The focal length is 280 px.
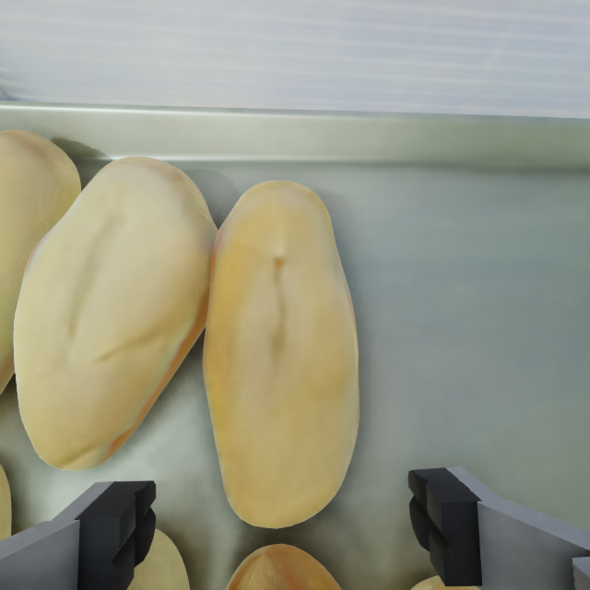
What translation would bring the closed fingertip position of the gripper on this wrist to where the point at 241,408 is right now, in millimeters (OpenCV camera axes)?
(-16, -17, 21)

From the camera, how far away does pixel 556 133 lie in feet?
0.519

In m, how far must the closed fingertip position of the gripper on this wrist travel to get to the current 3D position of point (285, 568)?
0.041

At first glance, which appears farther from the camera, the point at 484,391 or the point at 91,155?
the point at 91,155

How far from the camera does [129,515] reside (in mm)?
65

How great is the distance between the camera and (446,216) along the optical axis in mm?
163

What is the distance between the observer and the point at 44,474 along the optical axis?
120 mm

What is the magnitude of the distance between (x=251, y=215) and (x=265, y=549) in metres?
0.128

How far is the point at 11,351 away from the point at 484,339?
0.216 meters

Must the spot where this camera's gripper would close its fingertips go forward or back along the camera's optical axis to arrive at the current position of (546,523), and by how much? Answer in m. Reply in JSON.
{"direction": "back", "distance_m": 0.025}

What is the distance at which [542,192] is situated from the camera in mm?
170

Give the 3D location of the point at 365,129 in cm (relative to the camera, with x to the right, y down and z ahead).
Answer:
(3.9, -9.2, 15.7)

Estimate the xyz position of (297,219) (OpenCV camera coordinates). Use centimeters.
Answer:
(0.1, -3.1, 11.7)

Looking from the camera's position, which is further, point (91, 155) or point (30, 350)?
point (91, 155)

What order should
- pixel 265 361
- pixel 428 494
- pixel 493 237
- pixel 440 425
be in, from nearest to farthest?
pixel 428 494, pixel 265 361, pixel 440 425, pixel 493 237

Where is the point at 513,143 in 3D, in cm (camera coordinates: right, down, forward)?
(12.5, -8.7, 16.3)

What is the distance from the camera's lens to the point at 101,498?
6.8 cm

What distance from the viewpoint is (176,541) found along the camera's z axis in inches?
4.54

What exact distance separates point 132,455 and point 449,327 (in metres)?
0.160

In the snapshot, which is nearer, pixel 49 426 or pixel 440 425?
pixel 49 426

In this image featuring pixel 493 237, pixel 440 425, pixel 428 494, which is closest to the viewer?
pixel 428 494

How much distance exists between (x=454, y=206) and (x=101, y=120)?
0.657ft

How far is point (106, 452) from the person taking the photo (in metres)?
0.110

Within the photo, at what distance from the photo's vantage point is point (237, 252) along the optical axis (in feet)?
0.384

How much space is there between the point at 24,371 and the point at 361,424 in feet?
0.442

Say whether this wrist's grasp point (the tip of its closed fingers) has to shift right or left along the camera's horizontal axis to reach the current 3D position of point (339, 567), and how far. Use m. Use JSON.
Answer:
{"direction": "right", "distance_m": 0.021}
